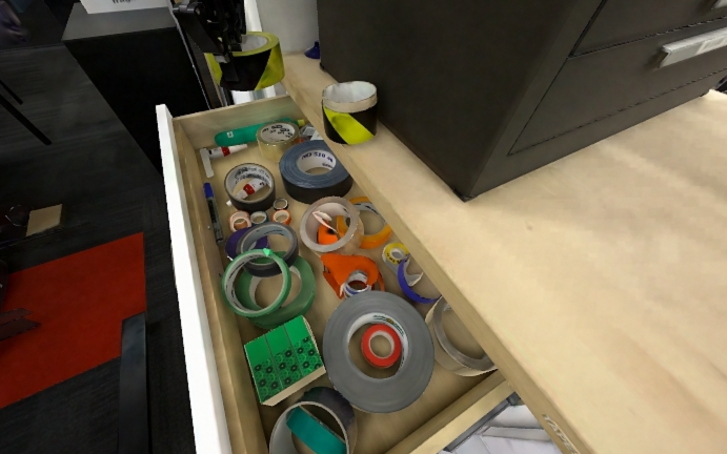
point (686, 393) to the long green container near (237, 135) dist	76 cm
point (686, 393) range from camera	23 cm
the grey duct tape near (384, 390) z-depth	30 cm
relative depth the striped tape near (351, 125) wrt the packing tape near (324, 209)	-8 cm
